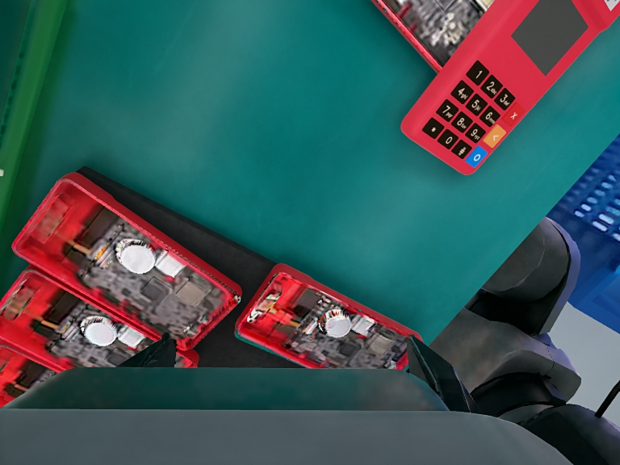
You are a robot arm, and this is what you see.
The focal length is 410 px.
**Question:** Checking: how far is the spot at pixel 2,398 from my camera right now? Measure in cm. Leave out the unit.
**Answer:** 30.2

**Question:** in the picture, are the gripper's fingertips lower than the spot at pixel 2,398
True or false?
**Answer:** false

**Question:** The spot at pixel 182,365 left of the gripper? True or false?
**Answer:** true

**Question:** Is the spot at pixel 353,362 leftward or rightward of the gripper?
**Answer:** right

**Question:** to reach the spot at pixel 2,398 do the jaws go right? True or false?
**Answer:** false

